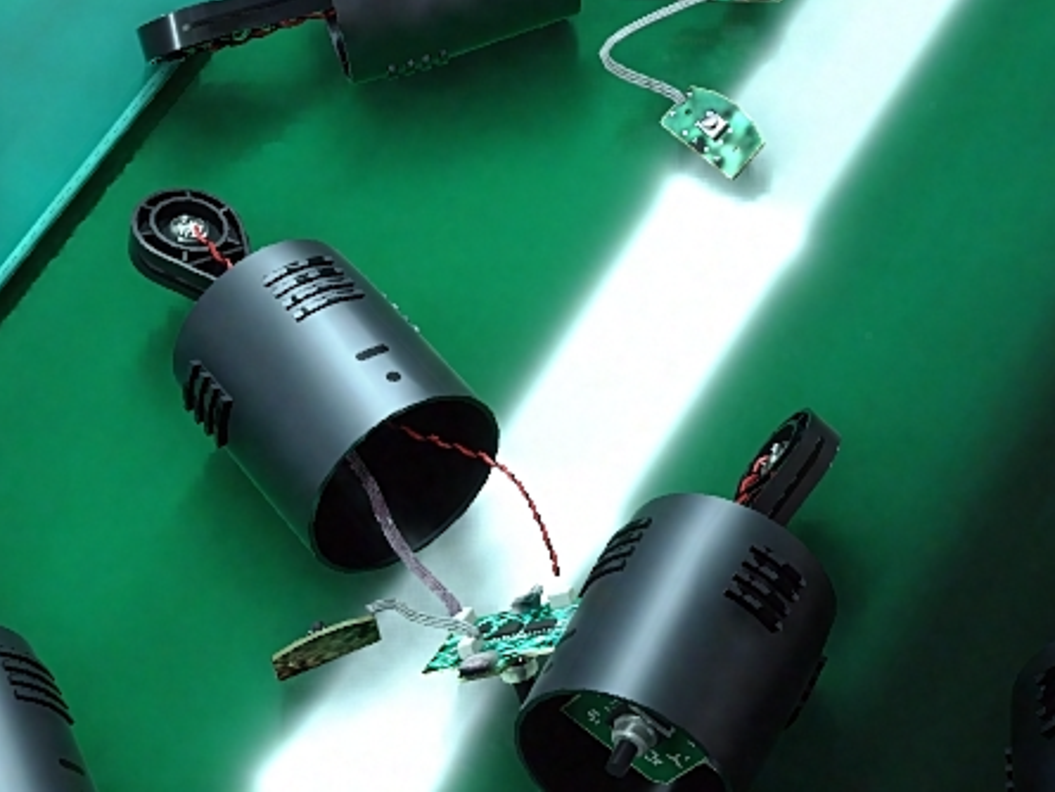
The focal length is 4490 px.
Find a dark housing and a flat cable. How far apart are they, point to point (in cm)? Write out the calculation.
Dark housing: at (691, 639), depth ~ 102.4 cm
Flat cable: at (411, 563), depth ~ 109.5 cm
Gap in the image plane ~ 6.5 cm
Depth gap = 109.5 - 102.4 = 7.1 cm
Straight-line distance = sqrt(gap in the image plane**2 + depth gap**2) = sqrt(6.5**2 + 7.1**2) = 9.6 cm
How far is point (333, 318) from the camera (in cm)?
109.6
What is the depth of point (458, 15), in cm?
119.2
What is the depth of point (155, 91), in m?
1.216
